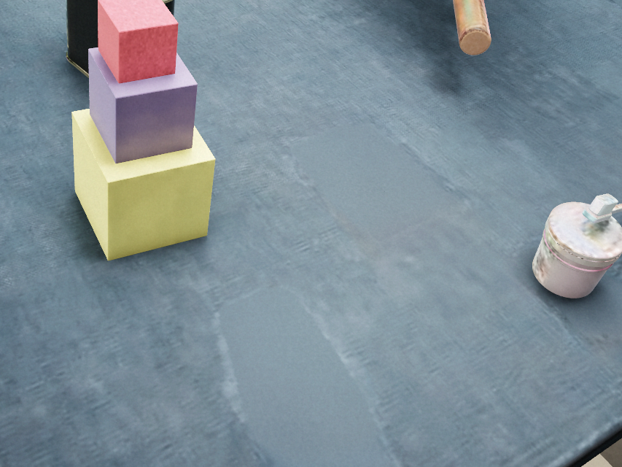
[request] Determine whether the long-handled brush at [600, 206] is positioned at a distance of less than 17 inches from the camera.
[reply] No.
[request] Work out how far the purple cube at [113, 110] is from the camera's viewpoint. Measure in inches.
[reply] 19.9 inches, roughly.
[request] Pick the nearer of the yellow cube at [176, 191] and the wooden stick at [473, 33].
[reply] That would be the yellow cube.
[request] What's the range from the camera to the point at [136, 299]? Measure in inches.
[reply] Around 21.6 inches.
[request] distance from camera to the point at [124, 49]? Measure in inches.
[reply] Roughly 19.2 inches from the viewpoint.
